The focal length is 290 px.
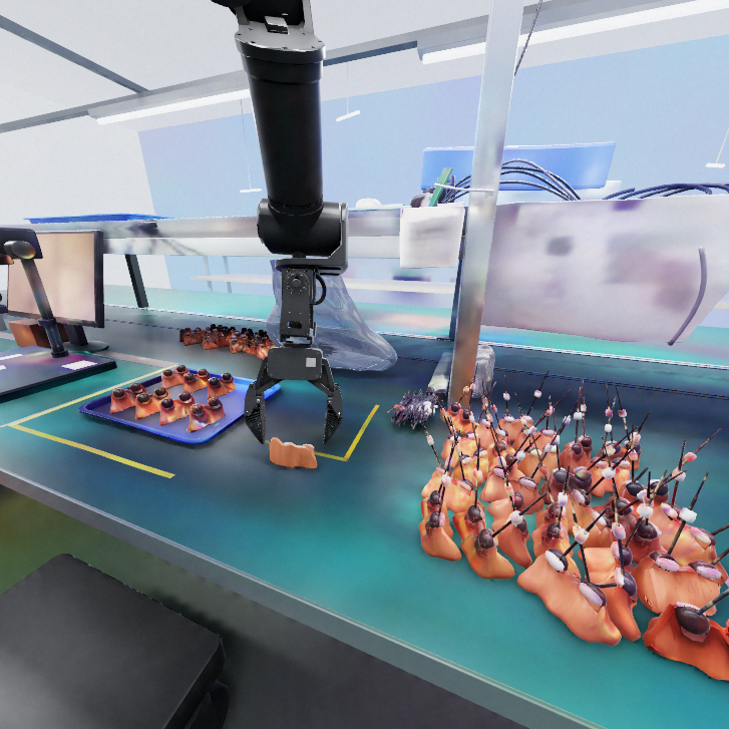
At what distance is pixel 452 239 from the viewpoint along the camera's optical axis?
0.469 m

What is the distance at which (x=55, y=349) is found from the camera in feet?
2.777

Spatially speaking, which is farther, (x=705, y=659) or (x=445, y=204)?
(x=445, y=204)

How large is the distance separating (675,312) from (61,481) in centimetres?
95.4

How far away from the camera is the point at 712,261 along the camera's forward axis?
42.1cm

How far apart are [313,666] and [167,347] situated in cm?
107.3

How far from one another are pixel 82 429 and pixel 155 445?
173 millimetres

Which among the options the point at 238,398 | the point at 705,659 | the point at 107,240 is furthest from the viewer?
the point at 107,240

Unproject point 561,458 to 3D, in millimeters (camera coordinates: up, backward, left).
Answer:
(-152, -469, -316)

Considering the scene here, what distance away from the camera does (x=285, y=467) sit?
18.08 inches

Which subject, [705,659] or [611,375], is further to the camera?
[611,375]

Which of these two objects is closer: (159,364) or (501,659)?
(501,659)

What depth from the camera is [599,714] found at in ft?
0.703

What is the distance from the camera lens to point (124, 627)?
66.1 centimetres

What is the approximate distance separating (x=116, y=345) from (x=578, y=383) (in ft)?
4.841

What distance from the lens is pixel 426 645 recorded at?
0.252 metres

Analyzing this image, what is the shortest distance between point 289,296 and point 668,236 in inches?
22.01

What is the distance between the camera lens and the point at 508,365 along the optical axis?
35.82 inches

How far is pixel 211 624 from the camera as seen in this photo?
906 mm

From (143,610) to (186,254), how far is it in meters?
0.870

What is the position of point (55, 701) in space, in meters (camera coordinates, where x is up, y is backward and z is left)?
(-0.631, -0.551, 0.578)

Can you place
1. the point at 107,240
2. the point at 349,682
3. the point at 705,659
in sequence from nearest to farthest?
the point at 705,659 < the point at 349,682 < the point at 107,240

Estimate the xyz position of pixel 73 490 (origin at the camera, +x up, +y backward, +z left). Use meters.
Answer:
(-0.176, -0.410, 0.405)
